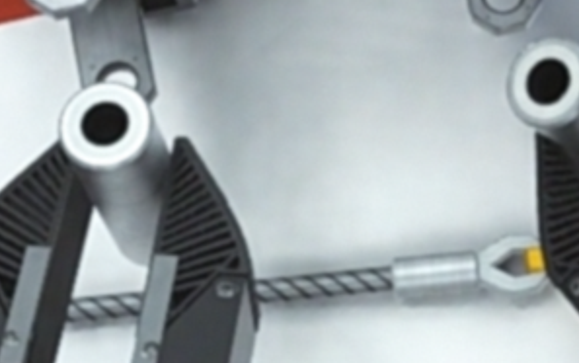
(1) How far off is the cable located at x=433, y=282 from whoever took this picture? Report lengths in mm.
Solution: 729 mm
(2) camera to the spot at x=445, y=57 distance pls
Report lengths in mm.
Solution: 765 mm
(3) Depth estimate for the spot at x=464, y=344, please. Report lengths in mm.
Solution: 735 mm
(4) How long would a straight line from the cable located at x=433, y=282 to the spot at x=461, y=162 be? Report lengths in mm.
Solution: 46 mm
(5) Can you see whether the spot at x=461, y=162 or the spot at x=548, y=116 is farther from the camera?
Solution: The spot at x=461, y=162
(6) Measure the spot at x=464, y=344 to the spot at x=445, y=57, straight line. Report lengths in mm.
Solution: 99 mm
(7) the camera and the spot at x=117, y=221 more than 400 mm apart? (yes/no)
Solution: Yes
